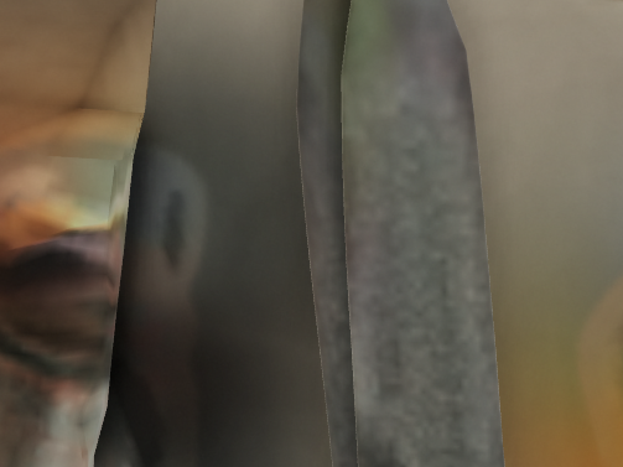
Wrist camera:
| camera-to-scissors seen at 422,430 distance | 104 mm. |
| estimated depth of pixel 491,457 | 104 mm. |
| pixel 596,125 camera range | 145 mm. |
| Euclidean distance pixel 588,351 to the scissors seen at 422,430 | 49 mm. |
